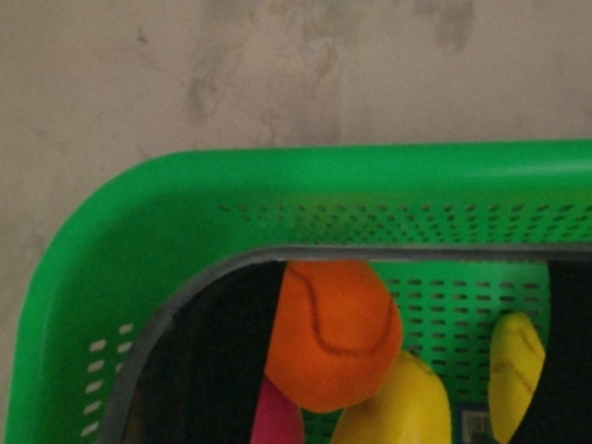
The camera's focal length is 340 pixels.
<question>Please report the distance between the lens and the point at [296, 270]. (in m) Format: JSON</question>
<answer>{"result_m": 0.144}</answer>
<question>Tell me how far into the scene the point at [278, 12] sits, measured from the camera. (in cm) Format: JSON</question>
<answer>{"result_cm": 22.2}</answer>
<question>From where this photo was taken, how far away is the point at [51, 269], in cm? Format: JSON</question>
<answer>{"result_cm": 11.9}</answer>
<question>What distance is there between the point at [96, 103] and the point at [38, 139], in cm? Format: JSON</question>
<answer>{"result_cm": 5.1}</answer>
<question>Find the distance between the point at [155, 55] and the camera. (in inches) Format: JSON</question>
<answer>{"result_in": 9.4}</answer>
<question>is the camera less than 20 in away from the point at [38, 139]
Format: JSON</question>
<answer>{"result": true}</answer>
